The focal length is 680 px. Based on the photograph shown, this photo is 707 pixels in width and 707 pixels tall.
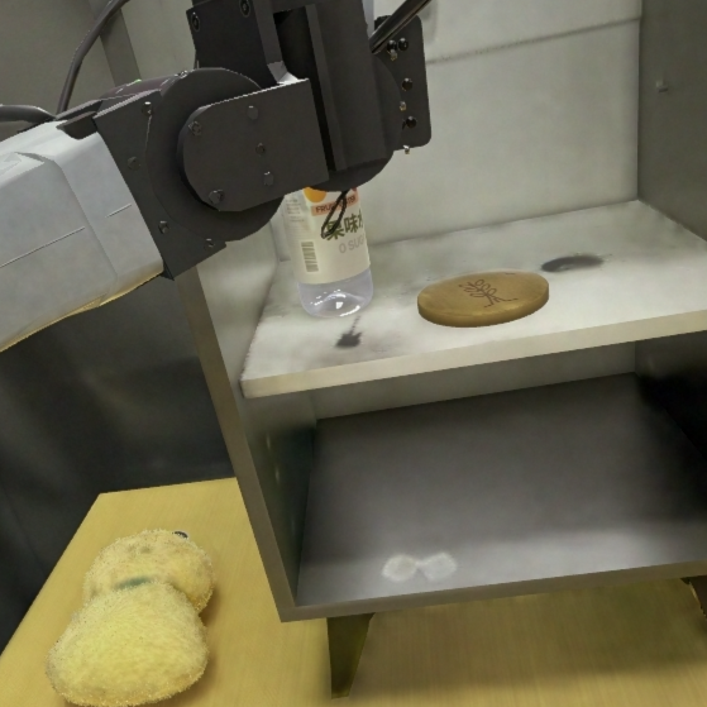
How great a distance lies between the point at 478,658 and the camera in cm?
62.0

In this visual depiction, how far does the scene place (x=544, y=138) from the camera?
67.8 centimetres

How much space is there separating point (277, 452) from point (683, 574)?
0.33m

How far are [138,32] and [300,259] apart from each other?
196mm

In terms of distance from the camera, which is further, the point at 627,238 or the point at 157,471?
the point at 157,471

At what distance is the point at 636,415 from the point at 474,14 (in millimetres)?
412

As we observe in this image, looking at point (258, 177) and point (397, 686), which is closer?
point (258, 177)

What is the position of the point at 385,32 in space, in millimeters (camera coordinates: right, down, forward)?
(14, -144, 317)

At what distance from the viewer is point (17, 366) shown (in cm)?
102.7

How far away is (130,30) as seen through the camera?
0.37 metres

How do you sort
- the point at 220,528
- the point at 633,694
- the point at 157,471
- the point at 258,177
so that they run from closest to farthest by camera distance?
the point at 258,177 → the point at 633,694 → the point at 220,528 → the point at 157,471

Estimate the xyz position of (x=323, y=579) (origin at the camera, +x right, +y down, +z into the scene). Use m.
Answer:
(-0.025, 0.189, 0.559)

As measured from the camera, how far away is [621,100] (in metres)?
0.66

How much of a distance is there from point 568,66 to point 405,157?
16.7cm

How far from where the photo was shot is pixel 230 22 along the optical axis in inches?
10.07

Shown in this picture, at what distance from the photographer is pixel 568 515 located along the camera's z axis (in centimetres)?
58.1

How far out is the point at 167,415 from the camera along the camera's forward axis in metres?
1.07
